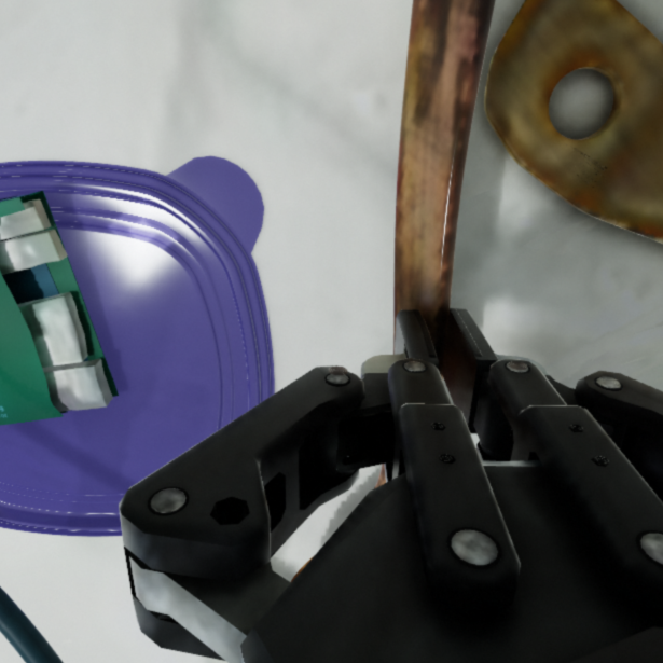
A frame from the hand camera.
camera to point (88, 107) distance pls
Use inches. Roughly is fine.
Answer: Approximately 8 inches
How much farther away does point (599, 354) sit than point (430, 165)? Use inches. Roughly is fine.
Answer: Approximately 3 inches
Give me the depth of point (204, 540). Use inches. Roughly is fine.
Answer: Approximately 3 inches
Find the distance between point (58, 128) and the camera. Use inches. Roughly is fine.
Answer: Approximately 8 inches
